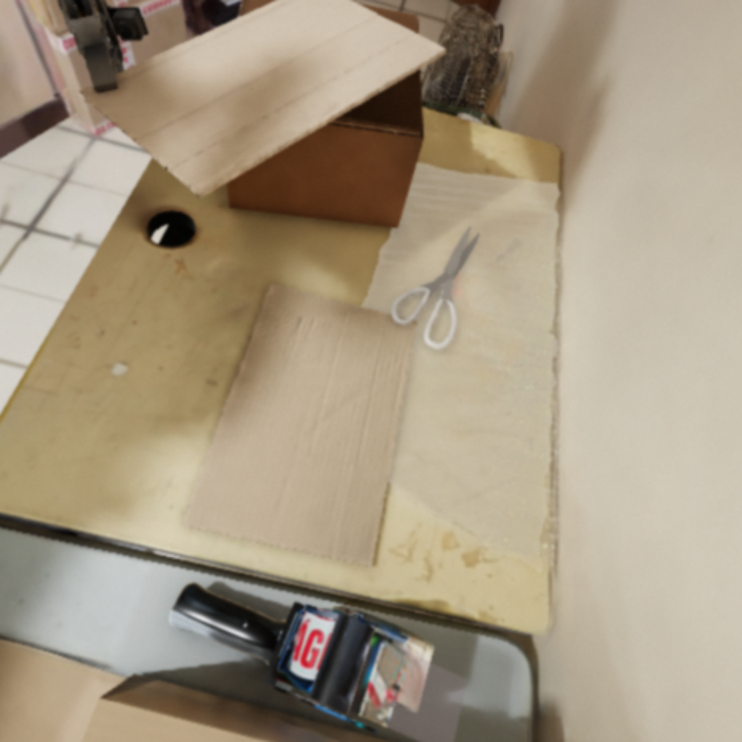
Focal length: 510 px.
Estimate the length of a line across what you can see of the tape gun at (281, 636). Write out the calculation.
Physical span ≈ 25.1 cm
Edge pixels: (178, 595), (461, 709)
Span in pixels = sqrt((461 - 178)^2 + (709 - 595)^2) = 305 px
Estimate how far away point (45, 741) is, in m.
0.418
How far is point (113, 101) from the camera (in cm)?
48.4
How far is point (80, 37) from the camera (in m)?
0.506
